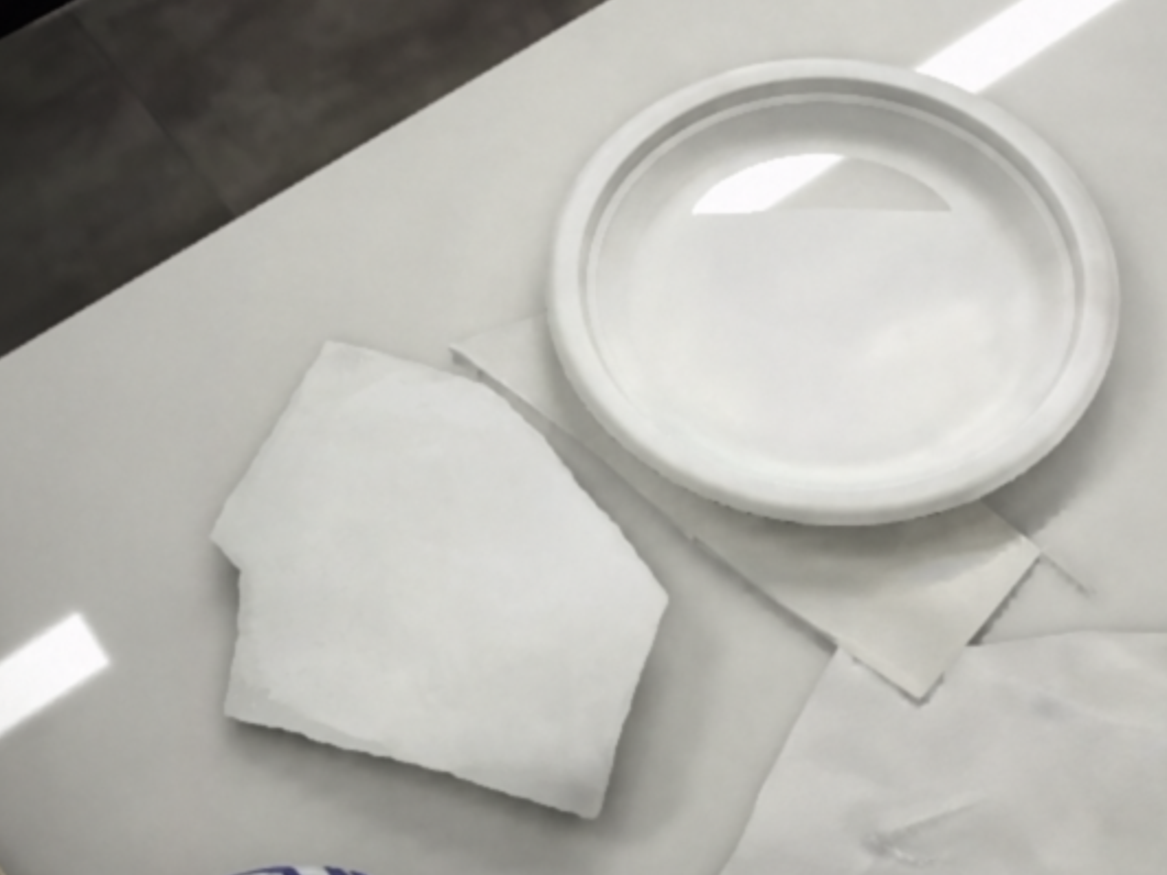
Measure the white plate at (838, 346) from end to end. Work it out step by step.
Real size ≈ 22.4 cm
Endpoints: (545, 293), (1118, 293)
Size in the image = 1118 − 545 = 573 px
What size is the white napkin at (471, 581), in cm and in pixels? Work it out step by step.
Real size ≈ 17.2 cm
Endpoints: (222, 510), (654, 634)
Size in the image = √((654 − 222)² + (634 − 510)²) = 449 px
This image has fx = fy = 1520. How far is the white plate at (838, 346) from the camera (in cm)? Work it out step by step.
Distance from the camera = focal length × real size ÷ size in the image = 1520 × 22.4 ÷ 573 = 59.4 cm
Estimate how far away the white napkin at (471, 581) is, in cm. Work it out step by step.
Distance from the camera = focal length × real size ÷ size in the image = 1520 × 17.2 ÷ 449 = 58.2 cm
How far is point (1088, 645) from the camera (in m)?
0.545
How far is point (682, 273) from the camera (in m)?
0.629
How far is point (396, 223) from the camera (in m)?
0.647
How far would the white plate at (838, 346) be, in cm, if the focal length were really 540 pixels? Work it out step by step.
Distance from the camera = focal length × real size ÷ size in the image = 540 × 22.4 ÷ 573 = 21.1 cm
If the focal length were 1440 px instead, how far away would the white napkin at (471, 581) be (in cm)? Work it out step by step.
Distance from the camera = focal length × real size ÷ size in the image = 1440 × 17.2 ÷ 449 = 55.2 cm
